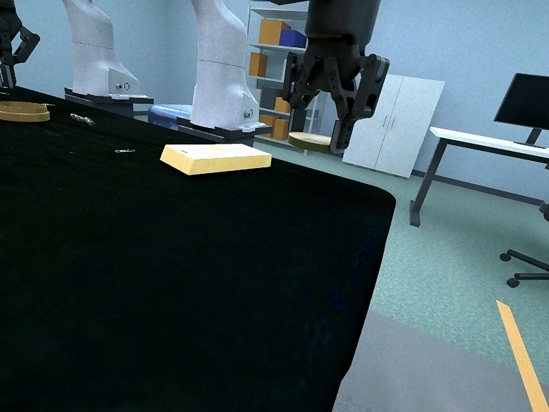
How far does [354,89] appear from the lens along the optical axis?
0.307 meters

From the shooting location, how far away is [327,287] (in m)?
0.189

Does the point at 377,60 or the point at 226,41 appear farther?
the point at 226,41

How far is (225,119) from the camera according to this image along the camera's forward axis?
2.069 ft

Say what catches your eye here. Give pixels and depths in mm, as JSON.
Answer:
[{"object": "pale yellow box", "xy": [204, 161], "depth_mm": 343}, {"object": "round container", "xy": [16, 108], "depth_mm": 457}, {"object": "round lid", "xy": [304, 138], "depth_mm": 332}]

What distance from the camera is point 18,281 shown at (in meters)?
0.154

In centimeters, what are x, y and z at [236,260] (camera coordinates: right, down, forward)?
(-2.9, 4.1, 20.2)

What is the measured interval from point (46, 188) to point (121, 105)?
760 mm

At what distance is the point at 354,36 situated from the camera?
27.2cm

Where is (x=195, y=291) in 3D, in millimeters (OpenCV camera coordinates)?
(-50, 54, 167)

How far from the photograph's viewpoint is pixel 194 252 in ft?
0.668

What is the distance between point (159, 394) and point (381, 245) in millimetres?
220

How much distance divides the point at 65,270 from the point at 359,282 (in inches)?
7.85

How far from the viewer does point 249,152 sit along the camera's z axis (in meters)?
0.420

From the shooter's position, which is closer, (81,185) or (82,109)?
(81,185)

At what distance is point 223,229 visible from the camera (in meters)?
0.241

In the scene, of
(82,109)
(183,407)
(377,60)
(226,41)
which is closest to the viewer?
(183,407)

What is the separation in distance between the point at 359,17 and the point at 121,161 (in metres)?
0.335
